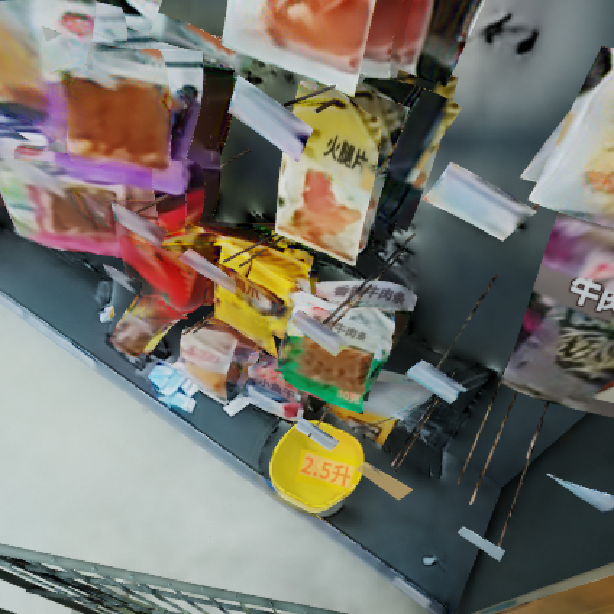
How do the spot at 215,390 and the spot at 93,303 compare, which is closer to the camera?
the spot at 215,390

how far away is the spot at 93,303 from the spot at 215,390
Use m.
0.557 m

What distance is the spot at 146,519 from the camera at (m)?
1.167 m

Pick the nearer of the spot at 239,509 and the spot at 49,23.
the spot at 49,23

